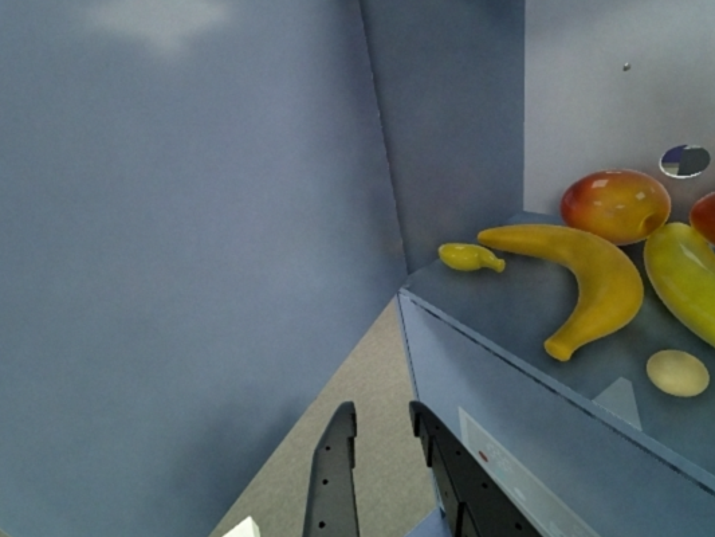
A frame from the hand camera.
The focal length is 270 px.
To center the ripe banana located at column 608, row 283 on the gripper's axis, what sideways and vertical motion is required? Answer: 16.2 centimetres to the right; 2.1 centimetres up
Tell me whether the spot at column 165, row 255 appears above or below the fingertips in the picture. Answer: above
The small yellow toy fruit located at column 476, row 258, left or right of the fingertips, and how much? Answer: 11.7 centimetres to the right
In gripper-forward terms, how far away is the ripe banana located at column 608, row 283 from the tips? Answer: 7.4 centimetres
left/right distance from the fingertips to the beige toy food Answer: 15.2 centimetres to the right
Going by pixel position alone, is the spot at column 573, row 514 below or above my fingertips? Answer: below
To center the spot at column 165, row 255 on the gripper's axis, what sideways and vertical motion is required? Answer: 8.5 centimetres to the left; 6.1 centimetres up
